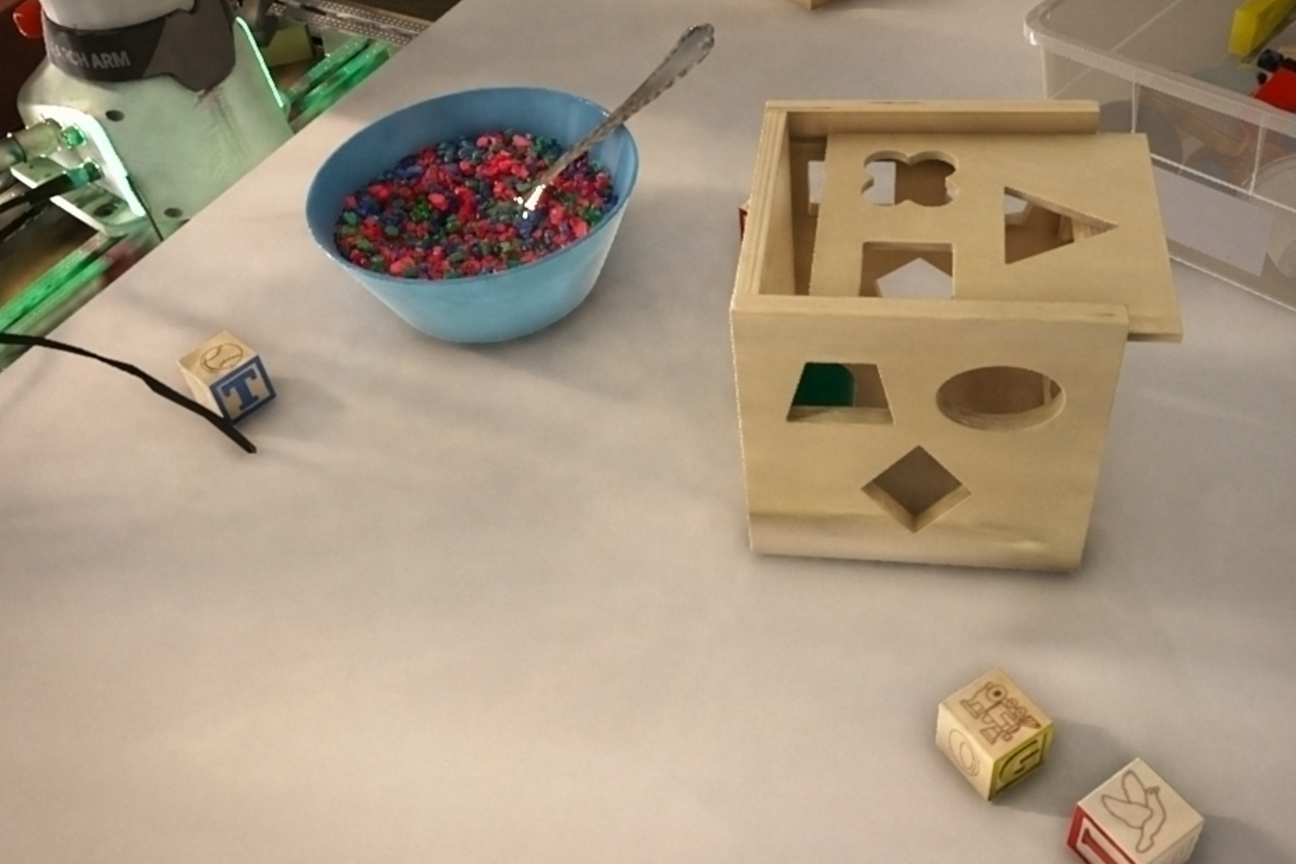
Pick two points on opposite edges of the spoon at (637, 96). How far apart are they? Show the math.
Physical size ≈ 15.0 cm
Endpoints: (507, 214), (713, 28)
Size in the image = √((713 − 507)² + (214 − 28)²) = 278 px
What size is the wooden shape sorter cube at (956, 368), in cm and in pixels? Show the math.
Physical size ≈ 19.6 cm
Endpoints: (956, 100), (956, 564)
Size in the image = 564 − 100 = 464 px
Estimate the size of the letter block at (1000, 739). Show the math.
Physical size ≈ 4.3 cm
Endpoints: (957, 691), (1030, 773)
Size in the image = √((1030 − 957)² + (773 − 691)²) = 110 px
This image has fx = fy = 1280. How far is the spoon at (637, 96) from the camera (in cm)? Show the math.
Depth = focal length × physical size ÷ size in the image = 1280 × 15.0 ÷ 278 = 69.1 cm
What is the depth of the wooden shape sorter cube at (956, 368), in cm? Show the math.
Depth = focal length × physical size ÷ size in the image = 1280 × 19.6 ÷ 464 = 54.1 cm
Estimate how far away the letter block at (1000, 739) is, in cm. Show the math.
Depth = focal length × physical size ÷ size in the image = 1280 × 4.3 ÷ 110 = 50.0 cm
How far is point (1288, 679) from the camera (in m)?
0.50
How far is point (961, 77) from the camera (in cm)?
81.8
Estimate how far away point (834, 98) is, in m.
0.81
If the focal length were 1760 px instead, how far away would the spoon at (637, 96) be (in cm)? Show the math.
Depth = focal length × physical size ÷ size in the image = 1760 × 15.0 ÷ 278 = 95.0 cm
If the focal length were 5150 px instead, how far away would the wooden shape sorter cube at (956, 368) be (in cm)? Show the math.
Depth = focal length × physical size ÷ size in the image = 5150 × 19.6 ÷ 464 = 217.5 cm
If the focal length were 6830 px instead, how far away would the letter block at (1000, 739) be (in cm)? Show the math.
Depth = focal length × physical size ÷ size in the image = 6830 × 4.3 ÷ 110 = 267.0 cm
